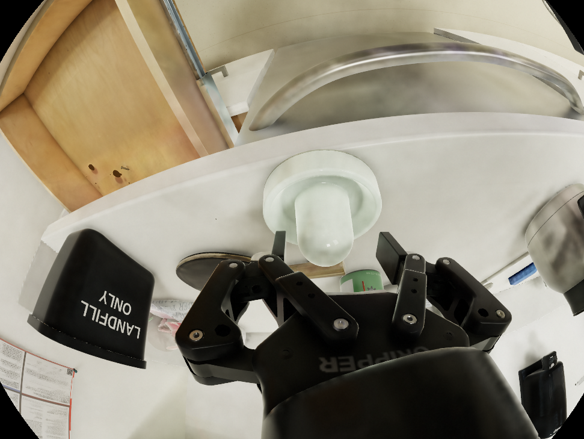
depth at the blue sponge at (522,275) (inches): 15
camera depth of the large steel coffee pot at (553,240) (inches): 7
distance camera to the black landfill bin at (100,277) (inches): 9
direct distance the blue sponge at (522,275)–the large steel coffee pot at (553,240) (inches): 14
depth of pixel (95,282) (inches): 9
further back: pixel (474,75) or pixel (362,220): pixel (474,75)
